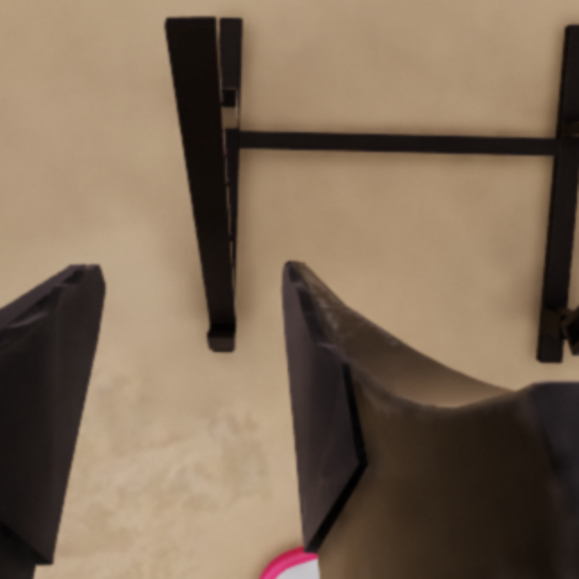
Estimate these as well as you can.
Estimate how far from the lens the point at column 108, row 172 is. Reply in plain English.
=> I'd say 24 cm.
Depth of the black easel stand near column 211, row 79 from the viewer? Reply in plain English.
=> That's 13 cm.
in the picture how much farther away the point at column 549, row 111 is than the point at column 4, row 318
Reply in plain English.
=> The gap is 16 cm.
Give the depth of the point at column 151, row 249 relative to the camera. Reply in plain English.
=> Somewhere near 25 cm.
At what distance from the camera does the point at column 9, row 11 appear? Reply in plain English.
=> The point at column 9, row 11 sits about 22 cm away.
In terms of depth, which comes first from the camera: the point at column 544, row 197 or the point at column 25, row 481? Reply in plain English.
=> The point at column 25, row 481 is closer.
